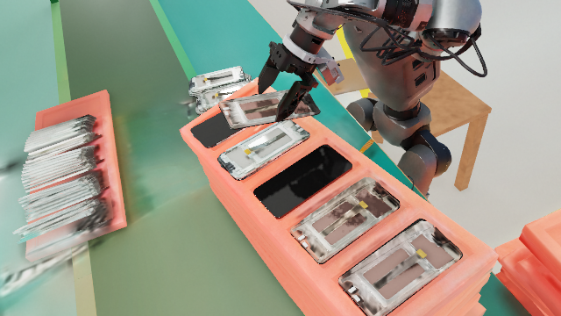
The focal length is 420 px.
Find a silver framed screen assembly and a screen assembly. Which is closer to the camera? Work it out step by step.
Silver framed screen assembly: pixel (248, 108), depth ≈ 68.5 cm
Screen assembly: pixel (416, 268), depth ≈ 55.0 cm
Comparison: 55.0 < 68.5
Closer: screen assembly
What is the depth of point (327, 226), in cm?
61.1
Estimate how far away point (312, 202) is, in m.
0.64
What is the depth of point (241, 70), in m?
1.23
